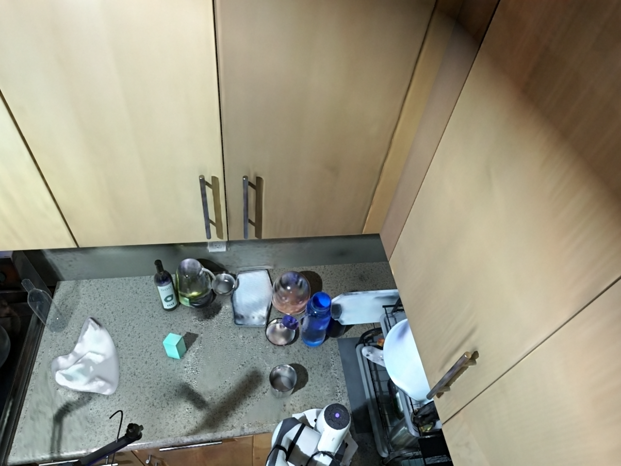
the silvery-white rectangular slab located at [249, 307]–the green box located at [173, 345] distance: 1 ft
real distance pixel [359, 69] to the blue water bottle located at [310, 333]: 3 ft
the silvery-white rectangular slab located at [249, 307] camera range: 5 ft
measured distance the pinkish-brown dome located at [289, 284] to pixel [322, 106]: 3 ft
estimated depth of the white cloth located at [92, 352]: 5 ft
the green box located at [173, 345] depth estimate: 5 ft
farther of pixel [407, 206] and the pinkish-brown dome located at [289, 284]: the pinkish-brown dome located at [289, 284]
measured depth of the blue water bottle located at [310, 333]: 5 ft
